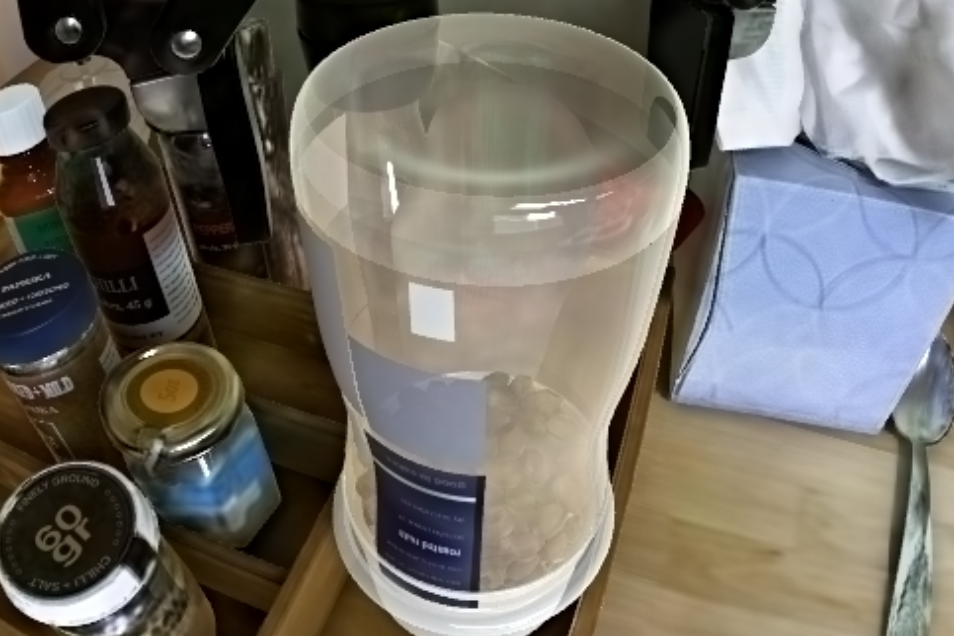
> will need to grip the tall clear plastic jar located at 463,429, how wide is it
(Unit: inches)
2.7
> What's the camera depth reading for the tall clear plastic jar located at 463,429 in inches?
6.0
